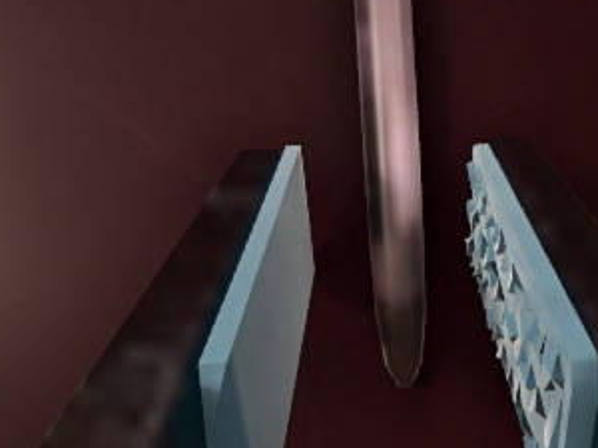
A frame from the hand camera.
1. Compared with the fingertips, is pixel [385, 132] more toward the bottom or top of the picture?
top
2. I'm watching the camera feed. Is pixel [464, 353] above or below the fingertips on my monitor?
below
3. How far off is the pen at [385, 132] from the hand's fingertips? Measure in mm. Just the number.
12
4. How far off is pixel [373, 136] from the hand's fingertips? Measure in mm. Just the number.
12
